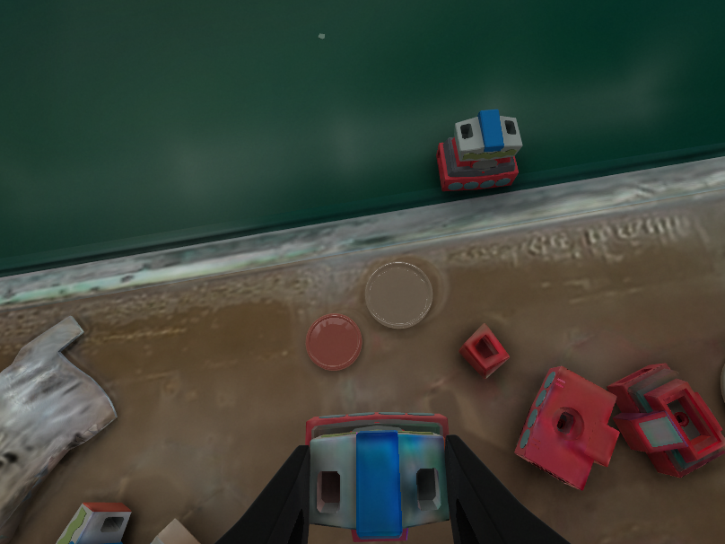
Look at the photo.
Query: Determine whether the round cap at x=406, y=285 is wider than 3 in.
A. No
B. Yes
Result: A
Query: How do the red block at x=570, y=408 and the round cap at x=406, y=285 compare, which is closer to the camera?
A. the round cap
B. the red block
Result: B
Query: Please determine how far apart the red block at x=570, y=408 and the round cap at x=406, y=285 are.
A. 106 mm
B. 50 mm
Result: A
